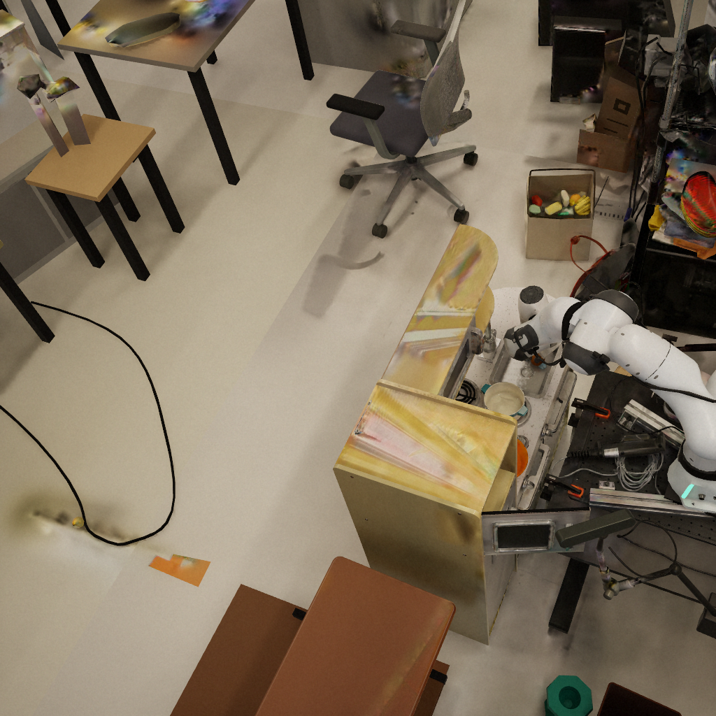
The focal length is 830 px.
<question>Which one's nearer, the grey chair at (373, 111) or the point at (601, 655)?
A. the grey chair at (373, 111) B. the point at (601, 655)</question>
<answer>B</answer>
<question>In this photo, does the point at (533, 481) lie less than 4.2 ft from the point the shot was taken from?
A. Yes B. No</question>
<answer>B</answer>
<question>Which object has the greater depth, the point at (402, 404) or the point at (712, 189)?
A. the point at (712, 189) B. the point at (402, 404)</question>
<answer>A</answer>
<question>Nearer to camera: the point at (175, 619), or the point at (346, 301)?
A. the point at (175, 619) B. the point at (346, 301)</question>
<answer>A</answer>
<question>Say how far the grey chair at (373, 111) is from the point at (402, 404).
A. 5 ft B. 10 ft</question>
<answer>A</answer>
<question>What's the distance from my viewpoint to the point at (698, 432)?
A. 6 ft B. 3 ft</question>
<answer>A</answer>
